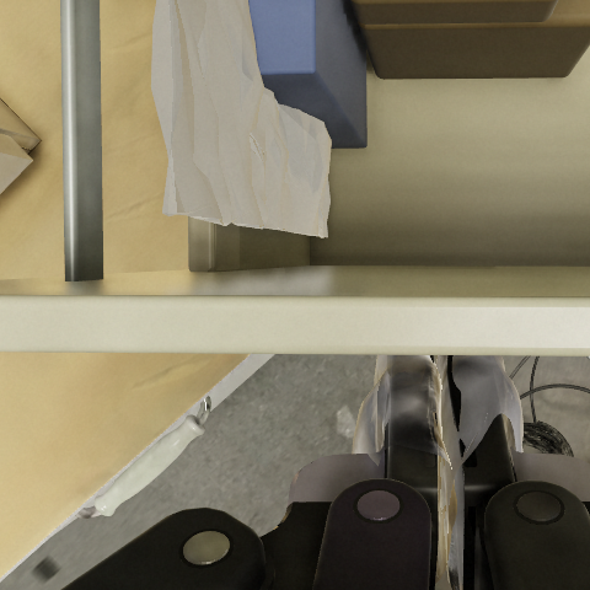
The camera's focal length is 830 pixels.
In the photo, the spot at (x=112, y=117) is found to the left of the gripper.
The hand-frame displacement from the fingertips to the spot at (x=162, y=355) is 158 mm left, 196 mm down and 321 mm forward.
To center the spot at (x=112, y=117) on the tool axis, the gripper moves 188 mm left and 59 mm down.
